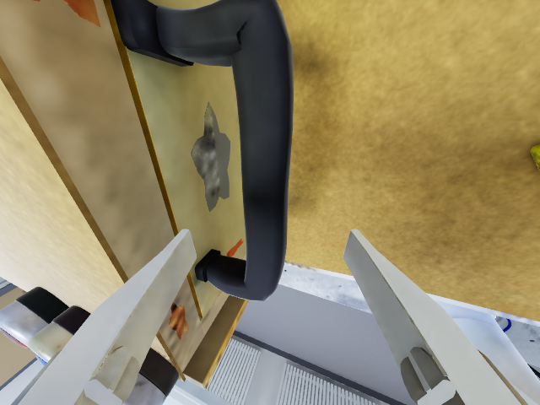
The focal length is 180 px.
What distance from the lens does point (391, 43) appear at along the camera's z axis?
0.182 meters

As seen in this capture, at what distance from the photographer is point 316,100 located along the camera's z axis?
0.744ft

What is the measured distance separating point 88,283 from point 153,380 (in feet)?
0.339

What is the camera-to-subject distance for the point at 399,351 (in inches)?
2.19

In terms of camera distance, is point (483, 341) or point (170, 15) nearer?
point (170, 15)

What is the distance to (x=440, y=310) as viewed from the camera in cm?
5.3

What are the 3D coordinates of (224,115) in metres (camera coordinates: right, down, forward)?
(-0.048, -0.091, 0.183)

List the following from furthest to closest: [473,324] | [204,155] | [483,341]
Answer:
[473,324], [483,341], [204,155]

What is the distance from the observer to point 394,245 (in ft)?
0.922

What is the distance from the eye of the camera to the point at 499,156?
0.193 meters

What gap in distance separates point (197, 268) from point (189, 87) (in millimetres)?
162

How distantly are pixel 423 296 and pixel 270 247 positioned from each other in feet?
0.318

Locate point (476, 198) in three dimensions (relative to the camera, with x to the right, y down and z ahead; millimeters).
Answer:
(255, -5, 217)

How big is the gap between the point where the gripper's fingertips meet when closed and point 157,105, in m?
0.114

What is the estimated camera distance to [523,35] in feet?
0.503

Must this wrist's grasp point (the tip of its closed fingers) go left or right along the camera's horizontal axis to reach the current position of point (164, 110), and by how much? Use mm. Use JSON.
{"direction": "left", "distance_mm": 72}

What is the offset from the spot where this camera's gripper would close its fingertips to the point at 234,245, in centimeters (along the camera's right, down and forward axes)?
(-5.2, 4.2, 16.3)

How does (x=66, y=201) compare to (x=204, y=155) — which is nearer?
(x=66, y=201)

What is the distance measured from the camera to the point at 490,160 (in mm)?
197

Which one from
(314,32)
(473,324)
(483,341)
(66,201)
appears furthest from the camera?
(473,324)

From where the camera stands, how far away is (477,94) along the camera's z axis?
0.583 feet

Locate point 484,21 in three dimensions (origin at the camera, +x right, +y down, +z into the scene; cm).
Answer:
(19.1, -16.1, 15.7)

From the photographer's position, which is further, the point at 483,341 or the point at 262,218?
the point at 483,341

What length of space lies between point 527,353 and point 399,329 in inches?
35.31

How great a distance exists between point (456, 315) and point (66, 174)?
56.0cm

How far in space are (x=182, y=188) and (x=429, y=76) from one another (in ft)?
0.883

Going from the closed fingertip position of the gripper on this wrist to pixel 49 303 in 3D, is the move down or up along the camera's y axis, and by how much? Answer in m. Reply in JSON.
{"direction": "down", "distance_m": 0.095}
